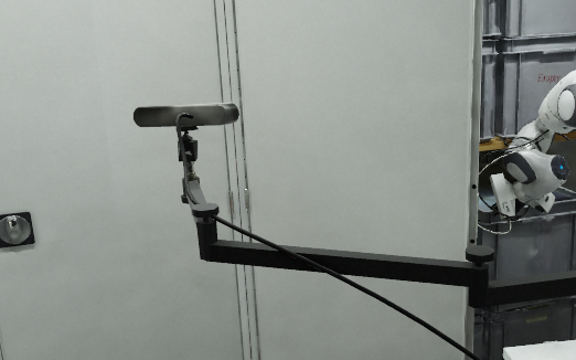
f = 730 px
Q1. Please determine how far apart the spot at pixel <146, 98> and the spot at pixel <473, 230> are.
A) 0.6m B) 0.9m C) 1.9m D) 1.3m
A1. B) 0.9m

Q2. Could you work out the distance between the spot at pixel <316, 21> and the spot at pixel <428, 104>?
A) 0.4m B) 0.7m
A2. A) 0.4m

Q3. Q: distance between the spot at pixel <546, 8> and the spot at pixel <4, 351>?
A) 1.0m B) 1.9m C) 3.3m D) 0.6m
A3. B) 1.9m

Q4. what depth is the spot at pixel <546, 8> at
A) 2.2m B) 3.7m
A4. A) 2.2m

